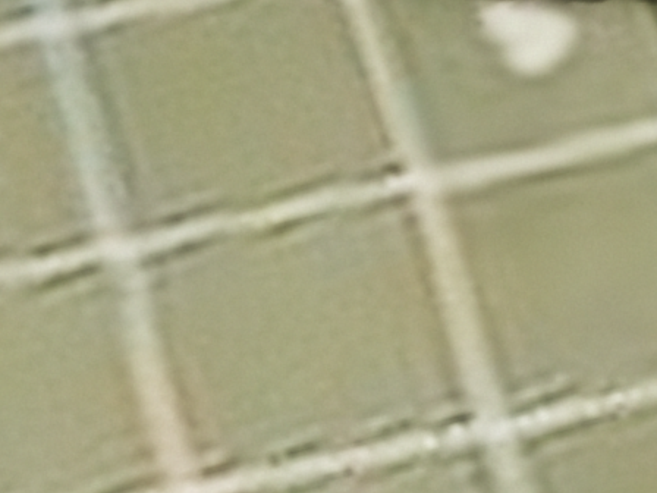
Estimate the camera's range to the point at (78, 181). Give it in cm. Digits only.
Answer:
78
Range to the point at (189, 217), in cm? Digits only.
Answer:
77
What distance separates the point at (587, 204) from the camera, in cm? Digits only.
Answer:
77
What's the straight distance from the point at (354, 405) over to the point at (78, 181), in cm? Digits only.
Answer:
6
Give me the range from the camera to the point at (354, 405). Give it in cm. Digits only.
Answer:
75
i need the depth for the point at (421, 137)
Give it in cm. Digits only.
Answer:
78
